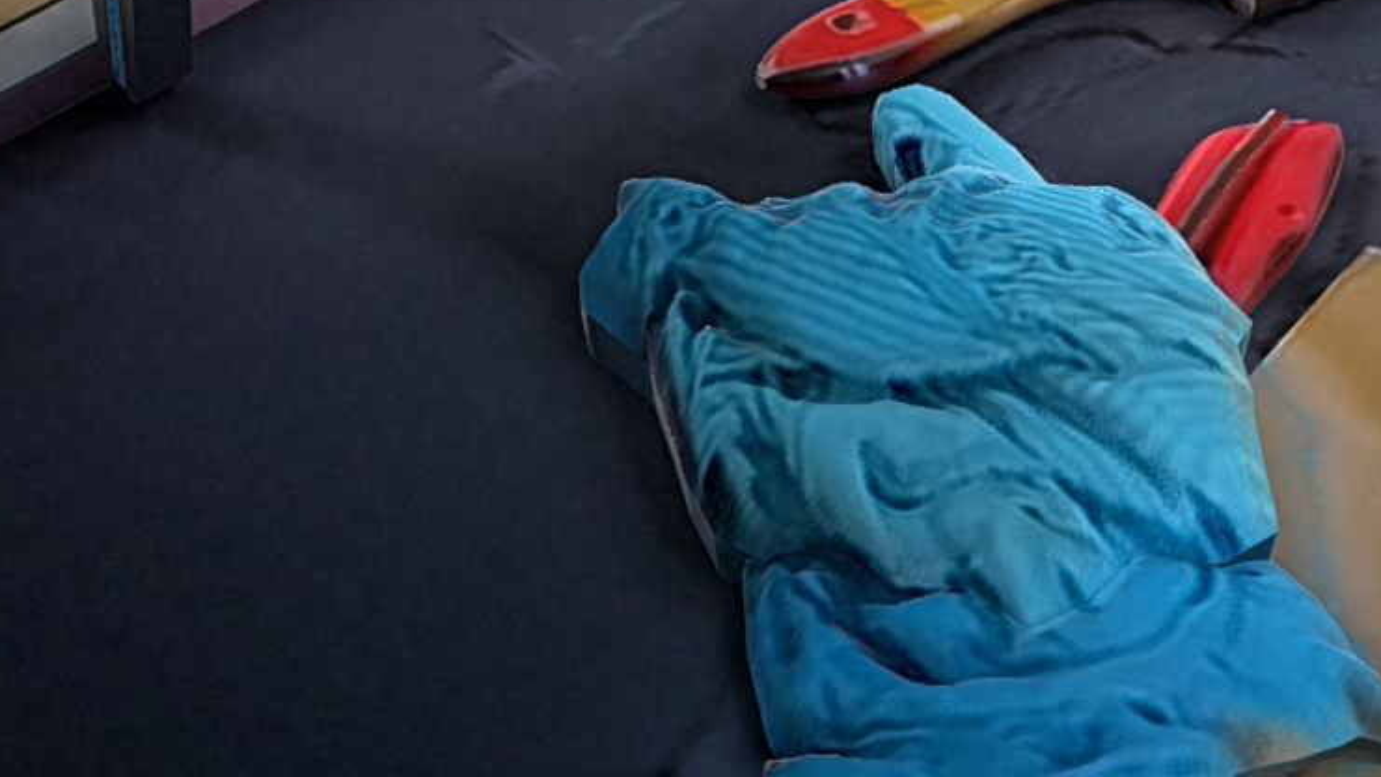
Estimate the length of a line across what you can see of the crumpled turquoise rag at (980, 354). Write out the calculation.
True span ≈ 11.9 cm
Opposite edges: (669, 445), (1214, 286)
Span in the image = √((1214 − 669)² + (445 − 286)²) = 568 px
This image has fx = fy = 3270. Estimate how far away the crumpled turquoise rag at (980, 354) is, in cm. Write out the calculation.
Depth = focal length × true span / span in the image = 3270 × 11.9 / 568 = 68.5 cm
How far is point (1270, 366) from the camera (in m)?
0.713
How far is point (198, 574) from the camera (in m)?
0.646
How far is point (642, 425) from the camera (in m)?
0.688
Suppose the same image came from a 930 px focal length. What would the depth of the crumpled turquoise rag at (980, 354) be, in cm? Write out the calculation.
Depth = focal length × true span / span in the image = 930 × 11.9 / 568 = 19.5 cm
